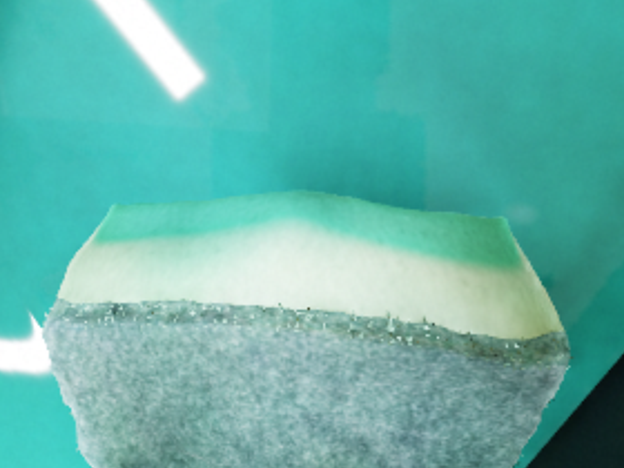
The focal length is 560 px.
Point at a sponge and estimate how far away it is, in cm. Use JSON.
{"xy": [252, 330], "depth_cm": 5.6}
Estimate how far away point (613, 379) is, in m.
0.145
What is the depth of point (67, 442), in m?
0.162
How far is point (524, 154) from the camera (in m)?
0.126
